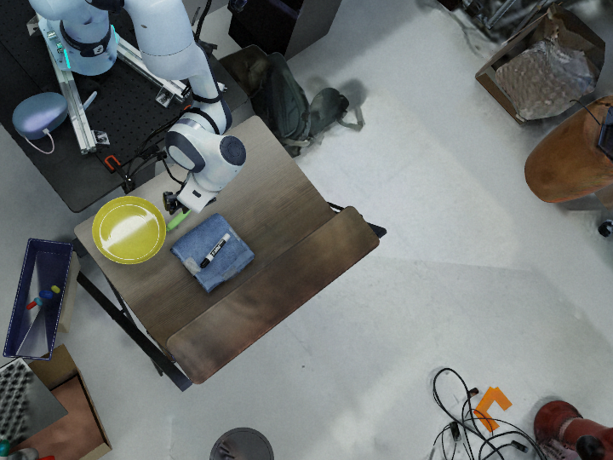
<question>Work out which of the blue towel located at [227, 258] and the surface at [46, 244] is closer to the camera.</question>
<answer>the blue towel located at [227, 258]</answer>
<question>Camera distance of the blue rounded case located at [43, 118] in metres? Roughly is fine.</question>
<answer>approx. 1.8 m</answer>
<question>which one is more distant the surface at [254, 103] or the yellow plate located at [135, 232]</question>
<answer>the surface at [254, 103]</answer>
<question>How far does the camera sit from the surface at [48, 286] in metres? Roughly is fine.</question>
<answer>approx. 2.3 m</answer>
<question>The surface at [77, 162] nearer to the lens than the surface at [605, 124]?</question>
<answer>yes</answer>
